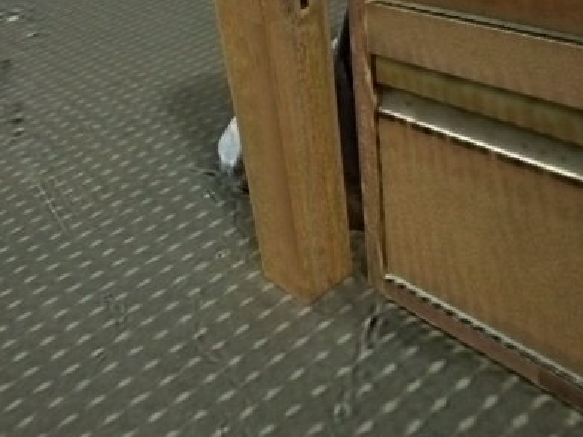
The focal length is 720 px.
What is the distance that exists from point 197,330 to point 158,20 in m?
0.869

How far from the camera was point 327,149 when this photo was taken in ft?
1.964

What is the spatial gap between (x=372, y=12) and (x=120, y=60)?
80.8cm

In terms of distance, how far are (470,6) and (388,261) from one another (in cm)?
25.7

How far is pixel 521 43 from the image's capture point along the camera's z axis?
16.75 inches

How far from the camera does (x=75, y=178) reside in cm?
90.8

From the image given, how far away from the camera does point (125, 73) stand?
116.5 cm

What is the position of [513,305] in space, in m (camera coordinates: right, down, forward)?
(0.164, 0.064, 0.544)

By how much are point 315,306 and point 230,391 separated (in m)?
0.118

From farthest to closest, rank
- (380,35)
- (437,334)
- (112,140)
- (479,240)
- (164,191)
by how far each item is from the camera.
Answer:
(112,140) > (164,191) > (437,334) > (479,240) > (380,35)

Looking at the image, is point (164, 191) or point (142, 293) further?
point (164, 191)

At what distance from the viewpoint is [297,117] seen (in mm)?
561

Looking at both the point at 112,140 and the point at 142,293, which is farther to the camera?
the point at 112,140

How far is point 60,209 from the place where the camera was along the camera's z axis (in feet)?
2.793

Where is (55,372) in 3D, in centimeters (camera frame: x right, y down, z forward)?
(-21.0, 13.7, 63.2)

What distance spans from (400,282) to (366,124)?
15.5 cm

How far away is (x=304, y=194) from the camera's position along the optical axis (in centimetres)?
60.1

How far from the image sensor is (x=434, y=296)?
61.1 centimetres

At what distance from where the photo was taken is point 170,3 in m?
1.428

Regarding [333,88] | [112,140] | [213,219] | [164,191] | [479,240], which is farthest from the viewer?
[112,140]

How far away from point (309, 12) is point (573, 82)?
7.86 inches

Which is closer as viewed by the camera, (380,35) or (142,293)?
(380,35)

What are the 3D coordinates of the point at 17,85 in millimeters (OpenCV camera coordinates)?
(-462, -224, 1186)
